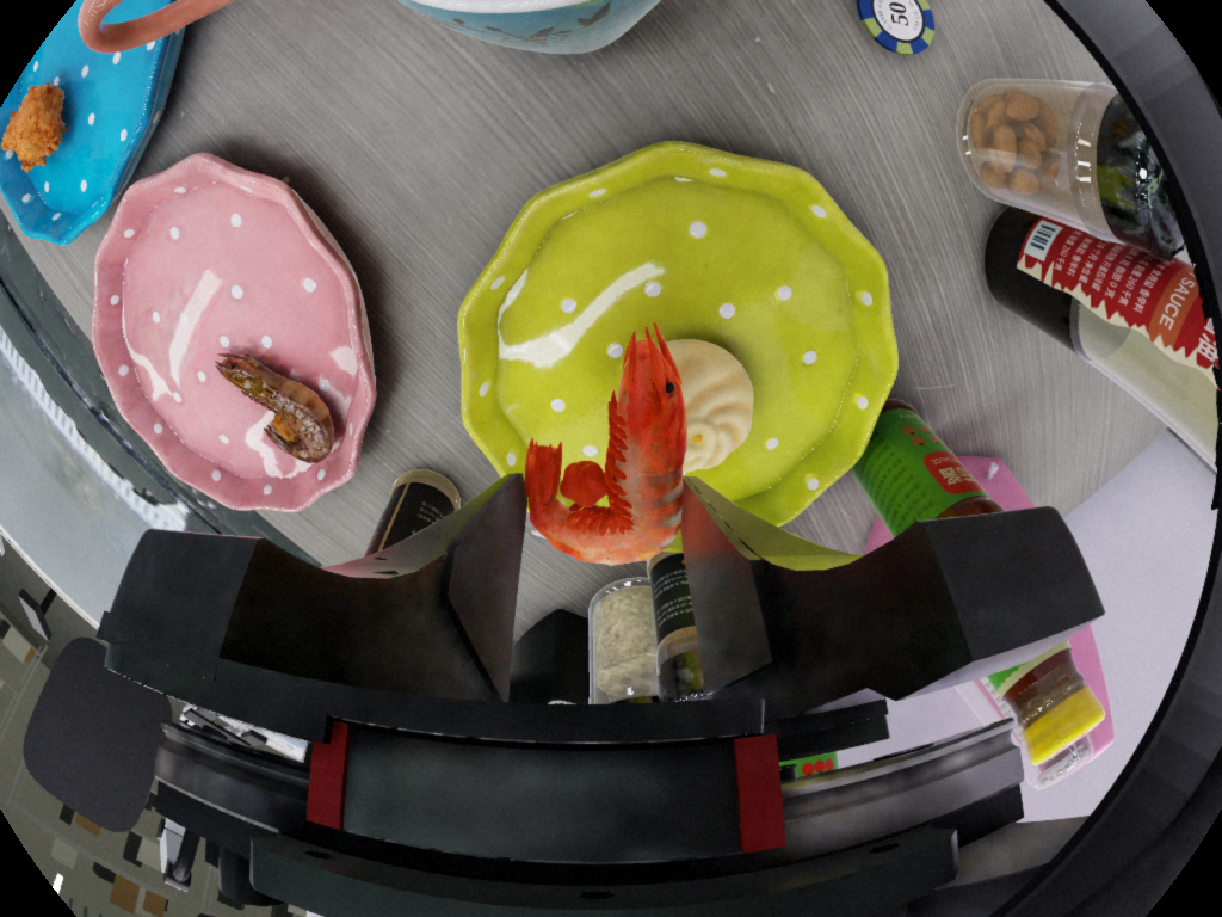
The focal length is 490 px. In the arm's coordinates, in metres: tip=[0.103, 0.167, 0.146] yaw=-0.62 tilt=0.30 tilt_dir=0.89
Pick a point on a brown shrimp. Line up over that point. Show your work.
Brown shrimp: at (298, 404)
Spot straight below the gripper: (598, 358)
Gap right in the image ≈ -0.142 m
Gap up in the image ≈ -0.004 m
Image right, in the arm's axes = (cos(yaw), sin(yaw)) = (cos(-0.62), sin(-0.62)) = (0.814, -0.581)
Image up, in the arm's axes = (-sin(yaw), cos(yaw)) = (0.581, 0.814)
Move = gap right * image right + gap up * image up = -0.142 * (0.814, -0.581) + (-0.004) * (0.581, 0.814) = (-0.118, 0.079) m
Target = tip + move = (0.103, 0.167) + (-0.118, 0.079) = (-0.015, 0.246) m
Length of the move = sqrt((-0.118)^2 + 0.079^2) = 0.142 m
Lined up before moving (within 0.02 m)? 0.142 >= 0.02, so no
